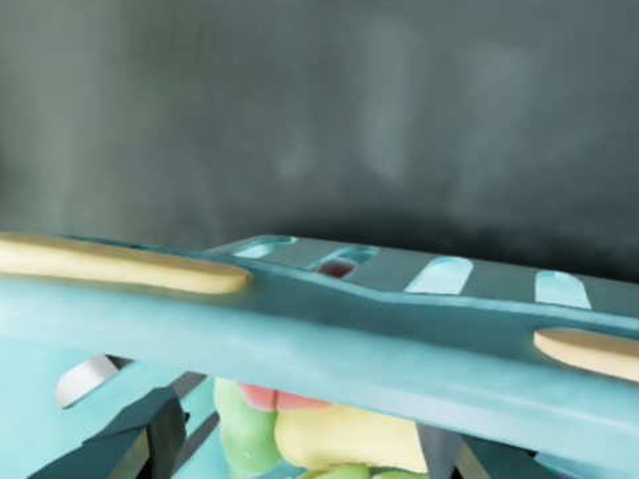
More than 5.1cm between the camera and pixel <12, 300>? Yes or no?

Yes

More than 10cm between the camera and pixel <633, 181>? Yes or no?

Yes

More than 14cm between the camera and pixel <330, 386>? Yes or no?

No

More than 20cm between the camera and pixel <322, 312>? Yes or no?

No

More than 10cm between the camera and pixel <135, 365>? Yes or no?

Yes

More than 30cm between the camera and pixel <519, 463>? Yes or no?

No

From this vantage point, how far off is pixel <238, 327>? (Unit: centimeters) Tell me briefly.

Somewhere near 9.8cm.

